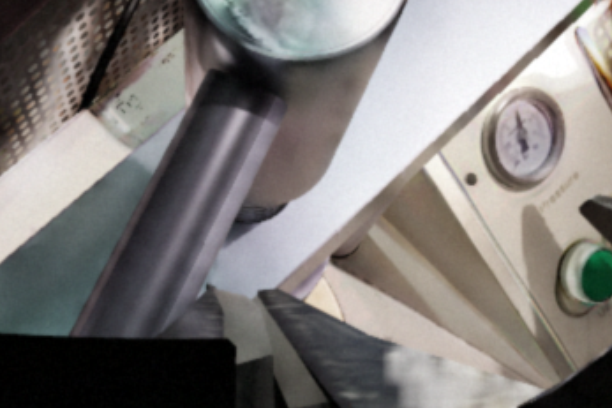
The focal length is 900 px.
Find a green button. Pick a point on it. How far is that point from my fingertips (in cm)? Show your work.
Where the fingertips would meet: at (239, 282), depth ≈ 10.6 cm
Green button: at (604, 283), depth ≈ 41.8 cm
Forward = object depth - fingertip depth = 41.8 - 10.6 = 31.2 cm
Right of the fingertips ≈ 18.2 cm
Down from the fingertips ≈ 6.0 cm
Straight-line distance = √(forward² + right² + down²) = √(31.2² + 18.2² + 6.0²) = 36.6 cm
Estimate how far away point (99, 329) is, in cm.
8.9
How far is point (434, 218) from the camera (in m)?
0.419
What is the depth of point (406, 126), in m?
0.184
